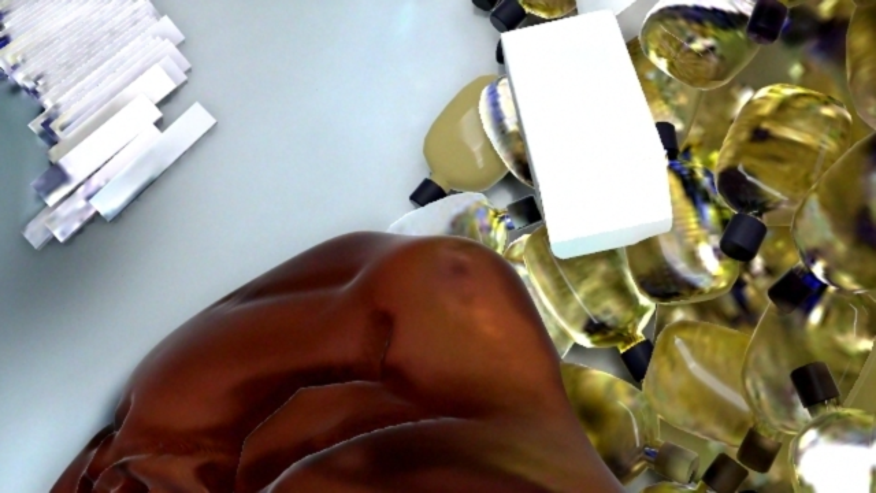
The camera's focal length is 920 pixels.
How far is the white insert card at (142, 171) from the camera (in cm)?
51.3
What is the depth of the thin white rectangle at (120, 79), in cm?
53.5
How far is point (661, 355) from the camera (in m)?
0.377
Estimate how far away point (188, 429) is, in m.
0.369
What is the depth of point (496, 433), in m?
0.339
